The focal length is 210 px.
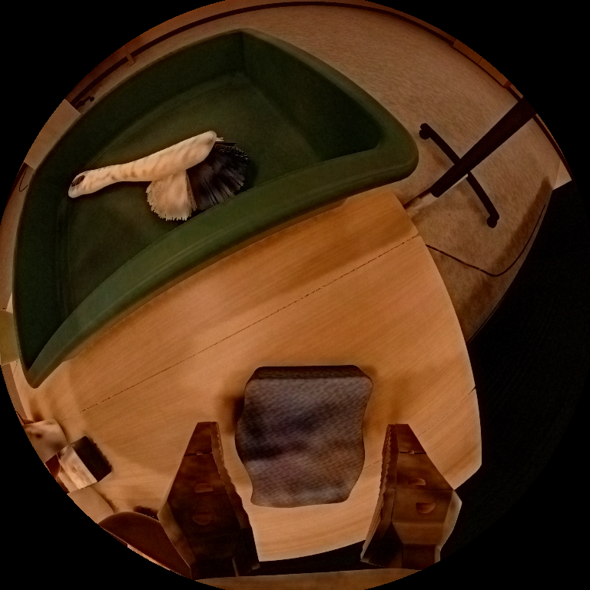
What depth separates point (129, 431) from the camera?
122 mm

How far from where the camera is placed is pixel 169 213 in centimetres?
11.8

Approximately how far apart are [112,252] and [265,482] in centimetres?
21.3

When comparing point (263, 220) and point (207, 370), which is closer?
point (263, 220)

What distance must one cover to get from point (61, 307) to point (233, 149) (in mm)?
241

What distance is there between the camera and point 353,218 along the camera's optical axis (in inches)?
5.35

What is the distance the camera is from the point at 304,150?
136 mm

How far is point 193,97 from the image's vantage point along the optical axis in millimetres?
145

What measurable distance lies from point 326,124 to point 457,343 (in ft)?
0.610

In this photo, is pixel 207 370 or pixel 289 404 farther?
pixel 207 370

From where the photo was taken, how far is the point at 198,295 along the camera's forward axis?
13.2cm

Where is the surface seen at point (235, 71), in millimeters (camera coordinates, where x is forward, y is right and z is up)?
(140, -73, 273)

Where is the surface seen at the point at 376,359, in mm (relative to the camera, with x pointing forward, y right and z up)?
(129, 55, -43)

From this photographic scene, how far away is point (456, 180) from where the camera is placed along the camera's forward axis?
1.353ft

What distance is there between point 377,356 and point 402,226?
96 mm

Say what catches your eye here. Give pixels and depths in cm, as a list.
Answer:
- brush (172, 170): 10.3 cm

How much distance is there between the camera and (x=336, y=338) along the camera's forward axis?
0.130m

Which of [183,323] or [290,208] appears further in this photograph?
[183,323]
